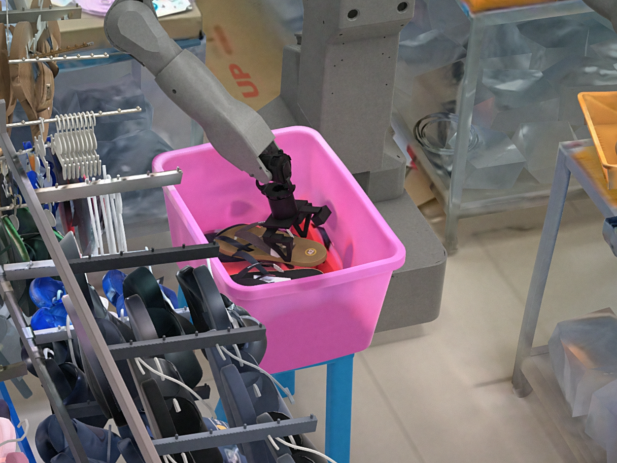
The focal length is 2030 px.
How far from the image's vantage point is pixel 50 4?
394.9 cm

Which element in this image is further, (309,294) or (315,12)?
(315,12)

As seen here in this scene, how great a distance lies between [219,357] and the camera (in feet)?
10.468

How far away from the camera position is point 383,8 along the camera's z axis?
453.8cm

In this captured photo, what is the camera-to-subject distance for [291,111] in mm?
5085

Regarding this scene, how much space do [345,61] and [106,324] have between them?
4.940ft

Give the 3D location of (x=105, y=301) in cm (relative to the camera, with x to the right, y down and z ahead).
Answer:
(-44.2, 15.1, 442.5)

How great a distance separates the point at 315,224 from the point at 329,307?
237 millimetres

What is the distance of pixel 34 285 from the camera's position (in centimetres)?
386.8

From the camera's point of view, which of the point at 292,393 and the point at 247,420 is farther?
the point at 292,393

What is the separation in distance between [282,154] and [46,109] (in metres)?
0.612

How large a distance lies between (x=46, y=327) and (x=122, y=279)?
0.710 ft

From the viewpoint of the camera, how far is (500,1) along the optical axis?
5005mm

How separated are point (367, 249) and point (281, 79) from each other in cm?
85.1

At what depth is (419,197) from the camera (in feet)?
18.271

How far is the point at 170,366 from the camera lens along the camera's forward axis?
325.3 centimetres

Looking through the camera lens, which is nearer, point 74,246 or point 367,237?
point 74,246

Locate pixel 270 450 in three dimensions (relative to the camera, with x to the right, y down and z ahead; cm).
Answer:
(-6.0, 34.2, 317.7)

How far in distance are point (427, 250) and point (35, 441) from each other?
5.790 ft

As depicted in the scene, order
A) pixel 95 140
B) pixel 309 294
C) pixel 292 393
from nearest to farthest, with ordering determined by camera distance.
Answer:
pixel 95 140 → pixel 309 294 → pixel 292 393

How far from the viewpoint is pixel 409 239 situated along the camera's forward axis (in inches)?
200.49

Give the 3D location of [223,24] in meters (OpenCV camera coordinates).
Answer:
(-0.262, -0.637, 6.265)

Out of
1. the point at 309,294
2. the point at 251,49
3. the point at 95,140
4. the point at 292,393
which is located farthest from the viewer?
the point at 251,49
